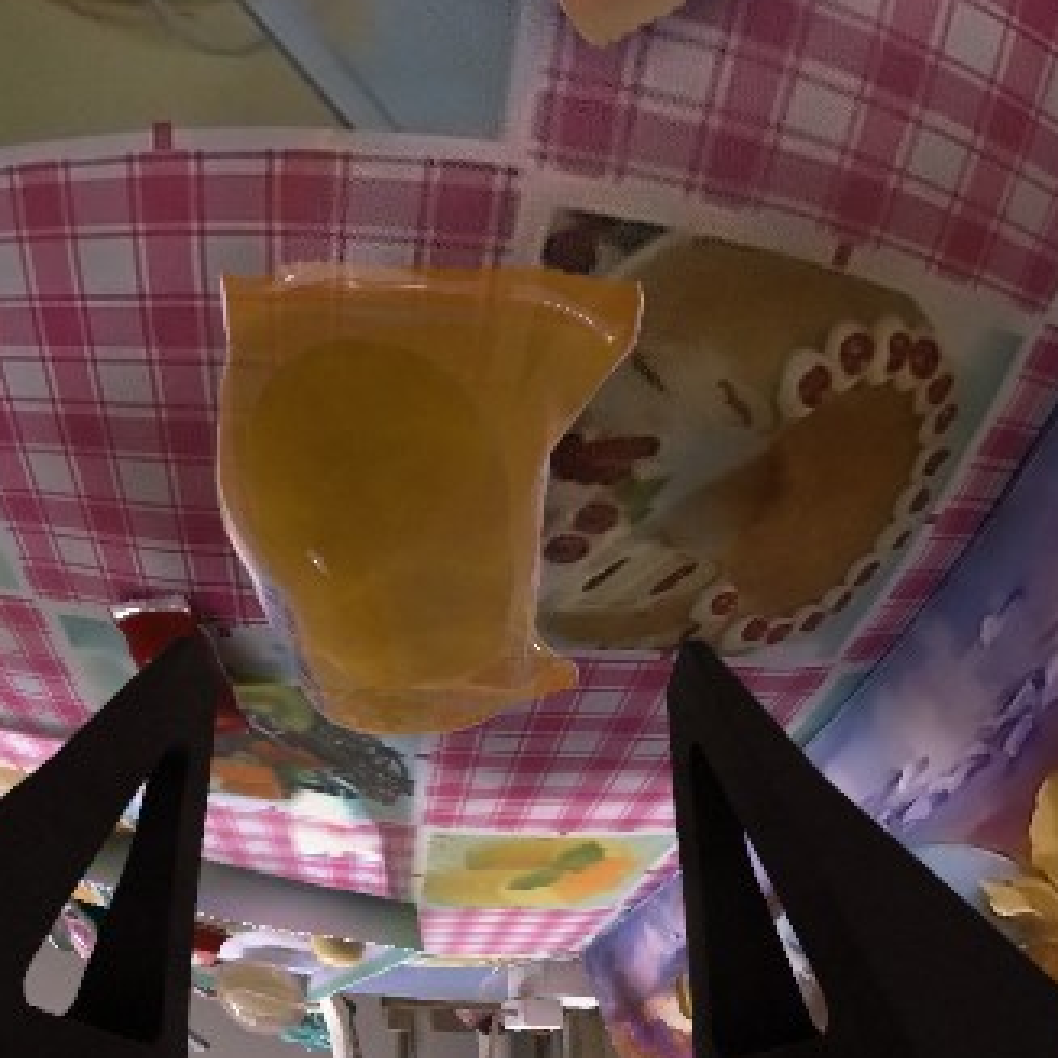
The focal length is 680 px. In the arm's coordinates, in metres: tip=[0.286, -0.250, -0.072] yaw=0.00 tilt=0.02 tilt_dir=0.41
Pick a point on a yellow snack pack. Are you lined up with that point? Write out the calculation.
Yellow snack pack: at (338, 451)
Where the gripper would land: (437, 638)
Gap right in the picture ≈ -0.011 m
Gap up in the picture ≈ 0.034 m
Picture right, in the arm's axes = (cos(yaw), sin(yaw)) = (cos(0.00), sin(0.00)) = (1.000, 0.000)
Picture up, in the arm's axes = (-sin(yaw), cos(yaw)) = (0.000, 1.000)
Move = gap right * picture right + gap up * picture up = -0.011 * (1.000, 0.000) + 0.034 * (0.000, 1.000) = (-0.011, 0.034) m
Target = tip + move = (0.286, -0.250) + (-0.011, 0.034) = (0.275, -0.216) m
Distance to move = sqrt((-0.011)^2 + 0.034^2) = 0.036 m
Lined up (within 0.02 m)? 0.036 >= 0.02, so no
